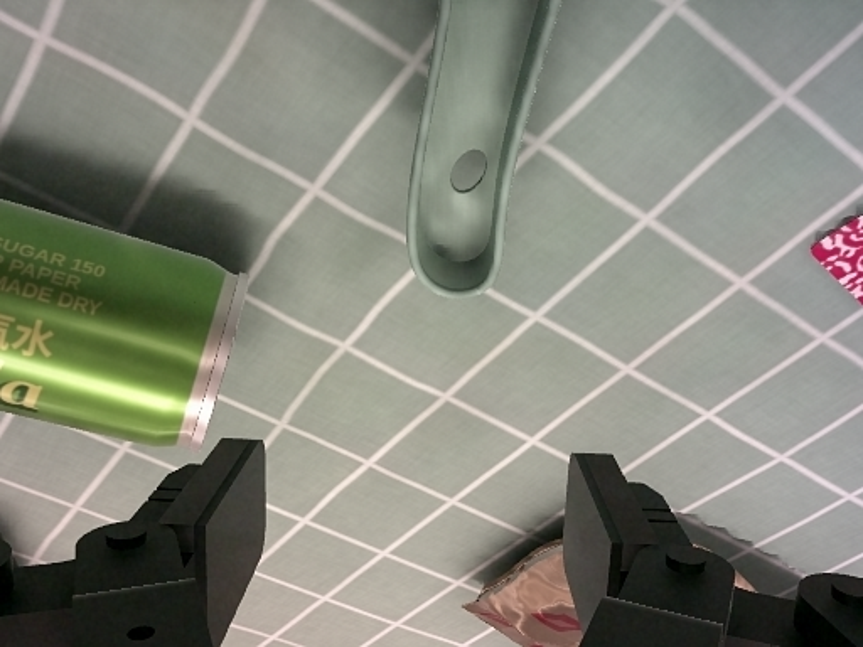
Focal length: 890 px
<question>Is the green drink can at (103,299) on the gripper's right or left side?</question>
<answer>left</answer>
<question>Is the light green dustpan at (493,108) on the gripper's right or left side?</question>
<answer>right</answer>
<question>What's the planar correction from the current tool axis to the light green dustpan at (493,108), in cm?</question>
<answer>right 1.5cm / up 6.8cm</answer>
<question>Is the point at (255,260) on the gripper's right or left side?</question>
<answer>left</answer>
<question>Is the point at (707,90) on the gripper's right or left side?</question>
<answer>right</answer>
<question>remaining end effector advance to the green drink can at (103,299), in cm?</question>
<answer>7.1cm</answer>
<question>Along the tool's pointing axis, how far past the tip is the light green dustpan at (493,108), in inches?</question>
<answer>2.1in</answer>
